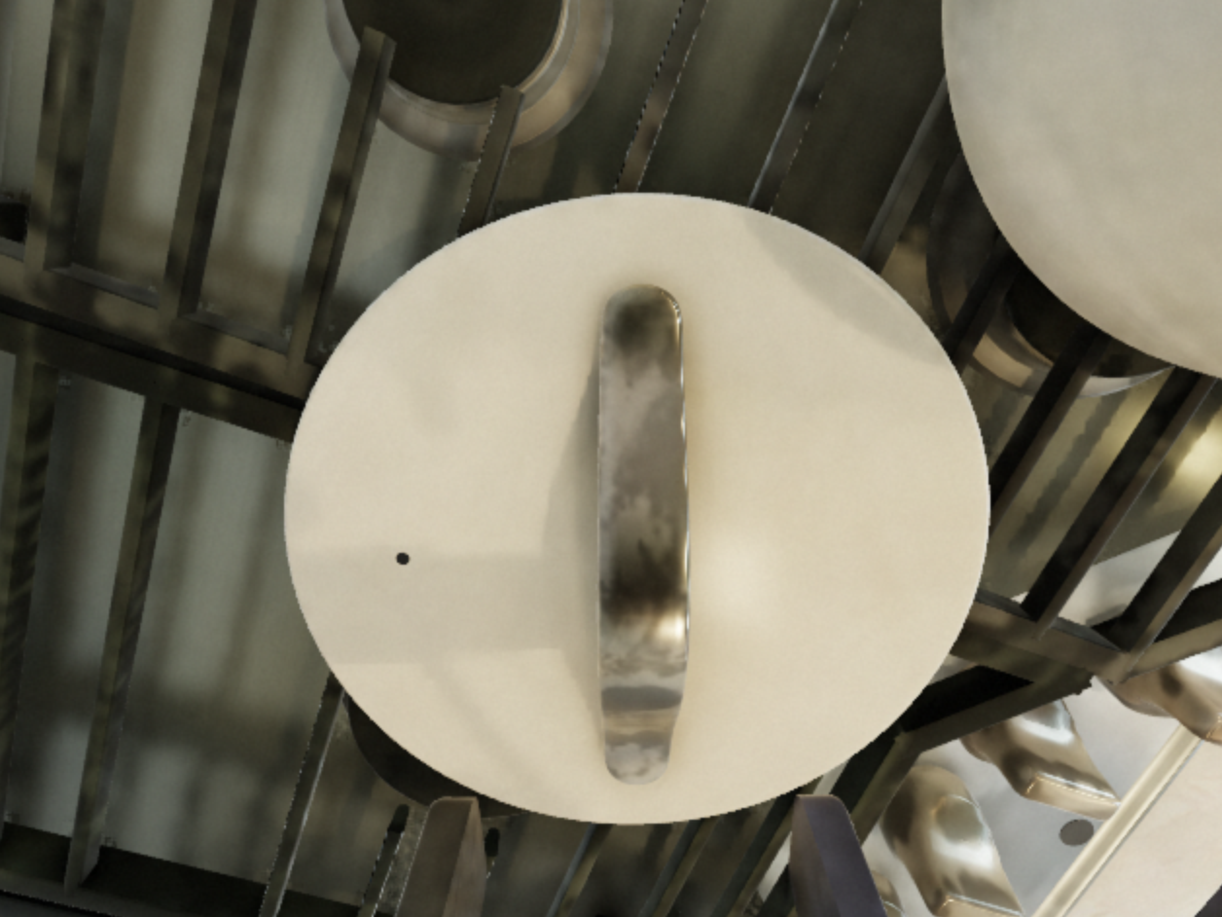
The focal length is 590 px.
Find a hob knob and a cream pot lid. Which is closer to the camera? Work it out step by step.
Hob knob: pixel (966, 873), depth ≈ 23.1 cm
Cream pot lid: pixel (613, 583), depth ≈ 13.7 cm
Compare the depths: 13.7 < 23.1
Closer: cream pot lid
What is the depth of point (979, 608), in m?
0.188
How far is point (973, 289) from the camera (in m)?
0.168
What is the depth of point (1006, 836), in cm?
27.4
